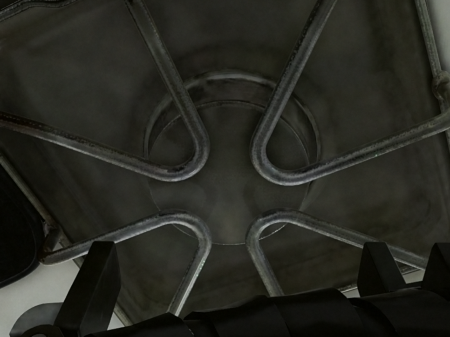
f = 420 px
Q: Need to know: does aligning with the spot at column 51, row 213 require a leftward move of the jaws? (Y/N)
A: Y
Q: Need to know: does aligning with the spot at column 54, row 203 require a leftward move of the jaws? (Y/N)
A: Y
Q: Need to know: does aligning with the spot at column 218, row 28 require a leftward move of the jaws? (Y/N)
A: Y
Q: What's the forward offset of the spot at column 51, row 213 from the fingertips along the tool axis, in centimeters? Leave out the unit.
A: 6.5
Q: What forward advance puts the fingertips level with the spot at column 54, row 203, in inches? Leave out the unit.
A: 2.7
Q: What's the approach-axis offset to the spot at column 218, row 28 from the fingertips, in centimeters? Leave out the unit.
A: 8.6
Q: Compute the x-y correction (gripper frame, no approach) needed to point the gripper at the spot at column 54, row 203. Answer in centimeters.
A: 10.3 left, 3.0 down
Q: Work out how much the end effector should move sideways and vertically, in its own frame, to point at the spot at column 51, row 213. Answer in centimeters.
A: 10.4 left, 3.4 down
